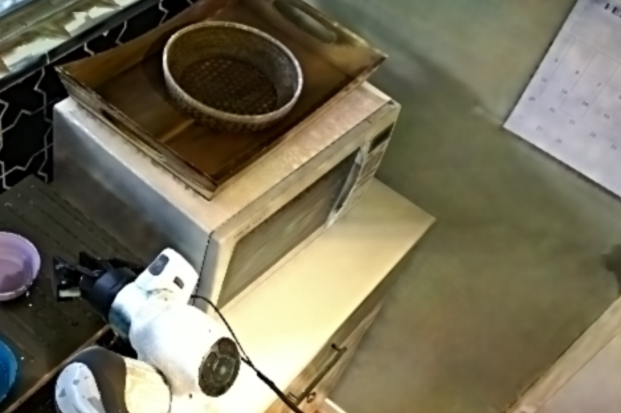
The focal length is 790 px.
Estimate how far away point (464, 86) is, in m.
1.537
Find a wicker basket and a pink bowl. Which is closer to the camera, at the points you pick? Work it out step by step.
Wicker basket: pixel (260, 93), depth ~ 143.8 cm
Pink bowl: pixel (17, 264), depth ~ 121.1 cm
Depths: 121.1 < 143.8
Closer: pink bowl
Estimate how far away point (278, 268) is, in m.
1.574
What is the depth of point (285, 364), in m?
1.489
